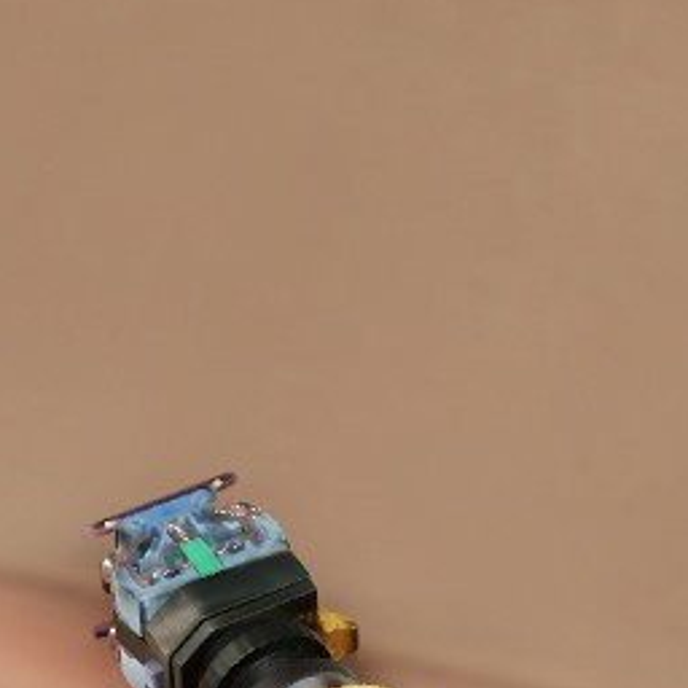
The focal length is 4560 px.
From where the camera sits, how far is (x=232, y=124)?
1.028 m

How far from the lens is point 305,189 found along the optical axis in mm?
1012

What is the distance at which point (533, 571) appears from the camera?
92.6 centimetres

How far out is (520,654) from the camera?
2.984 feet

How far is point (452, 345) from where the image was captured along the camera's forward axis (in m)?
0.975

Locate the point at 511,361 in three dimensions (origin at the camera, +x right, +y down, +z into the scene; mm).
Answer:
(36, 4, 971)

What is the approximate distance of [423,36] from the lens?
1.050 meters

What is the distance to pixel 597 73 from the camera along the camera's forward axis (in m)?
1.040

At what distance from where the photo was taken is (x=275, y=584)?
88.1 cm

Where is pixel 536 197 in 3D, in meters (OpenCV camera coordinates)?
(0.042, -0.032, 1.009)

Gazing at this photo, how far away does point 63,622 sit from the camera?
917mm

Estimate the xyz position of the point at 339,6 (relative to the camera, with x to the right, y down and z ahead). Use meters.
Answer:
(-0.001, -0.078, 1.058)
